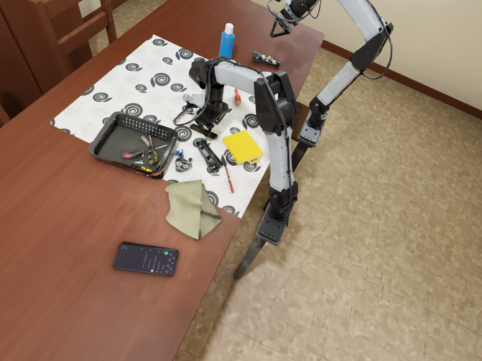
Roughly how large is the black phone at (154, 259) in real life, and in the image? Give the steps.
Actual size ≈ 16.6 cm
Opposite edges: (115, 254), (176, 263)
Size in the image = sqrt((176 - 115)^2 + (263 - 254)^2) = 62 px
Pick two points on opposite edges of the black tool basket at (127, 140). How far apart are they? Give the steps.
Actual size ≈ 23.6 cm
Opposite edges: (98, 132), (169, 156)
Size in the image = sqrt((169 - 98)^2 + (156 - 132)^2) = 75 px
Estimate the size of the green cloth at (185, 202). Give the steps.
Actual size ≈ 20.2 cm
Opposite edges: (175, 182), (203, 236)
Size in the image = sqrt((203 - 175)^2 + (236 - 182)^2) = 61 px
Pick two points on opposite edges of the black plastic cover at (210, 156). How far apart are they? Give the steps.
Actual size ≈ 12.6 cm
Opposite edges: (201, 139), (217, 169)
Size in the image = sqrt((217 - 201)^2 + (169 - 139)^2) = 34 px
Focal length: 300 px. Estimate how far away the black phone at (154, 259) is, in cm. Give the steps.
Depth = focal length * actual size / size in the image = 300 * 16.6 / 62 = 80.3 cm
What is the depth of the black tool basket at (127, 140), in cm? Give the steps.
Depth = focal length * actual size / size in the image = 300 * 23.6 / 75 = 94.4 cm
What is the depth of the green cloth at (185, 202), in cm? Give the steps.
Depth = focal length * actual size / size in the image = 300 * 20.2 / 61 = 99.3 cm
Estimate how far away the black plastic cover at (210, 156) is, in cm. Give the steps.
Depth = focal length * actual size / size in the image = 300 * 12.6 / 34 = 111.2 cm
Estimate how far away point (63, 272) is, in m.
0.79
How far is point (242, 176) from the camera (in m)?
1.06
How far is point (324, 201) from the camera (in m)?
2.07
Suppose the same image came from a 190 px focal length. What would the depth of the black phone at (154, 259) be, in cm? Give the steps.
Depth = focal length * actual size / size in the image = 190 * 16.6 / 62 = 50.9 cm
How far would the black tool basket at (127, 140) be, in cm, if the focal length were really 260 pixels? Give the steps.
Depth = focal length * actual size / size in the image = 260 * 23.6 / 75 = 81.8 cm
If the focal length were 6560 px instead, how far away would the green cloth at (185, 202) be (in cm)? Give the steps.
Depth = focal length * actual size / size in the image = 6560 * 20.2 / 61 = 2172.3 cm
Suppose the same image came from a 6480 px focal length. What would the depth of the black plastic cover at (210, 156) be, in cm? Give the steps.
Depth = focal length * actual size / size in the image = 6480 * 12.6 / 34 = 2401.4 cm
